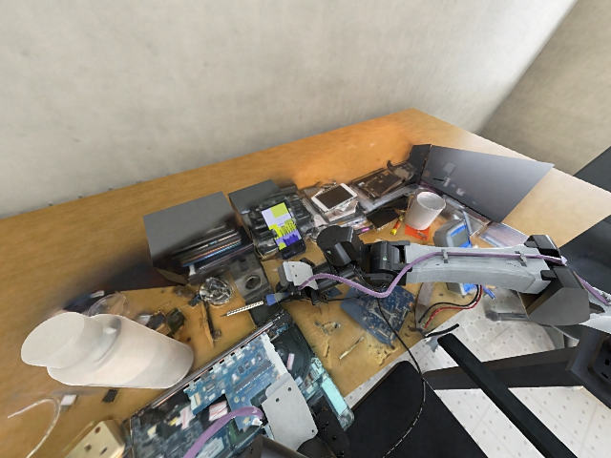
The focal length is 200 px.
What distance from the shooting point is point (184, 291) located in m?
0.492

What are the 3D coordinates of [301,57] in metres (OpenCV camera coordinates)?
(-0.017, -0.682, 0.792)

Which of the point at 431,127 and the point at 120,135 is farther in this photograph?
the point at 431,127

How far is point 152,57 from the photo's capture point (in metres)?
0.575

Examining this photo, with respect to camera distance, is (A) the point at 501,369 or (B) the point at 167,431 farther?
(A) the point at 501,369

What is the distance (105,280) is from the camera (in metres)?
0.503

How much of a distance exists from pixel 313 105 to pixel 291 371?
1.050 m

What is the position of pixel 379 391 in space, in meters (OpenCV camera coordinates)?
(0.249, 0.548, 0.670)

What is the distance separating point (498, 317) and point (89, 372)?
5.602 ft

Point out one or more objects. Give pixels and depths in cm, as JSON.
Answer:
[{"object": "black case", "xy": [263, 237], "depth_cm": 54.3}, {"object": "dark grey box", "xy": [174, 237], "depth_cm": 52.2}, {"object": "white tall bottle", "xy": [119, 348], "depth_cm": 23.9}, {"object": "dark blue motherboard", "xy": [368, 310], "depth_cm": 48.3}]

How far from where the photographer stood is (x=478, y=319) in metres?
1.242

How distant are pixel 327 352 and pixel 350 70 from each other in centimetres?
115.9

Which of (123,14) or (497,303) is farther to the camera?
(497,303)

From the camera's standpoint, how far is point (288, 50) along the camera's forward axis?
0.751 m

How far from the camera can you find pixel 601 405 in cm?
100.1

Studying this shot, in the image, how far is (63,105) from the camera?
0.544 meters

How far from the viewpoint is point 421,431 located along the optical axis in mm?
613

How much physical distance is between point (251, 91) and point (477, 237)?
96.7 centimetres
